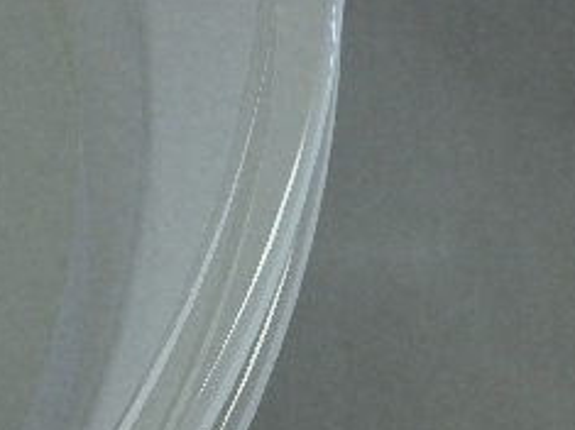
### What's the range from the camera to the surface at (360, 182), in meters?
Approx. 0.452 m

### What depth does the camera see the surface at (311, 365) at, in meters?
Approx. 0.441 m

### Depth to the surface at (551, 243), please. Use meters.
Approx. 0.449 m

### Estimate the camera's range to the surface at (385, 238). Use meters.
Approx. 0.449 m

